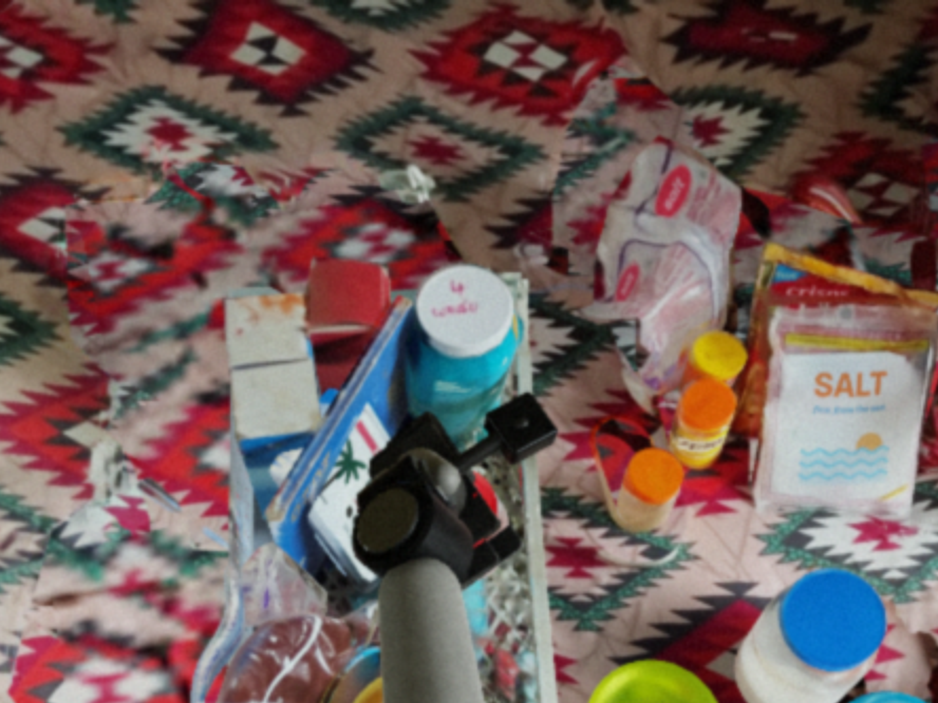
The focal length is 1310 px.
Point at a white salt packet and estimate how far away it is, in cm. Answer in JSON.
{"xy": [854, 446], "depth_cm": 119.1}
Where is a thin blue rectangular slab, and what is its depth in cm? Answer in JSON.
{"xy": [383, 353], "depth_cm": 110.3}
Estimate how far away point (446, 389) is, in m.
1.160
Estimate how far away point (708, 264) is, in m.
1.208
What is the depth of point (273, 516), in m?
1.038
